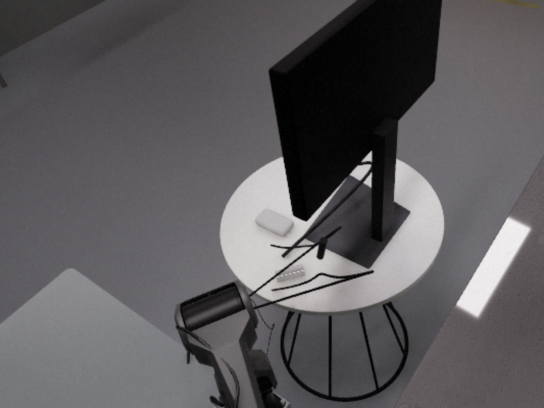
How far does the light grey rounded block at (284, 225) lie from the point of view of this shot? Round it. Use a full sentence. In this image, the depth of the light grey rounded block at (284, 225) is roughly 133 cm.
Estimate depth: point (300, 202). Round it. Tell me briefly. In camera coordinates, point (300, 202) has a depth of 93 cm.
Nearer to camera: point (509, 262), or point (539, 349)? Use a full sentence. In the depth comparison of point (509, 262) and point (539, 349), the closer one is point (539, 349).
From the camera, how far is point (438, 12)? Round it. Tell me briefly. The camera sees point (438, 12) at a depth of 109 cm.
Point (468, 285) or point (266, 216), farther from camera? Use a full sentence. Between point (468, 285) and point (266, 216), the greater distance from the camera belongs to point (266, 216).
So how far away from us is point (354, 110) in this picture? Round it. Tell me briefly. The scene depth at point (354, 110) is 95 cm.
